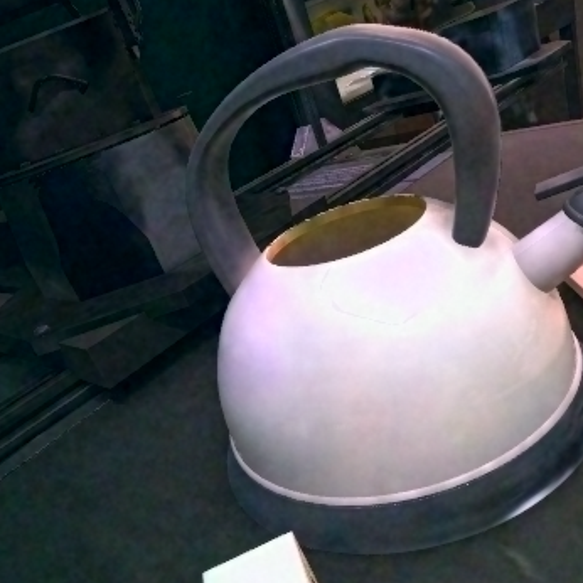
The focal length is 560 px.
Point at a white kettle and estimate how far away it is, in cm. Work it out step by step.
Location: (359, 320)
Endpoints: (387, 23), (466, 537)
Size in the image = √((466 - 387)² + (537 - 23)²) = 520 px
Physical size ≈ 13.1 cm
Distance from the camera = focal length · physical size / size in the image = 560 · 13.1 / 520 = 14.1 cm
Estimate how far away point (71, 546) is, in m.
0.203
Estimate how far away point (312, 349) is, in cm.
15.0
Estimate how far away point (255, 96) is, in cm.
15.6
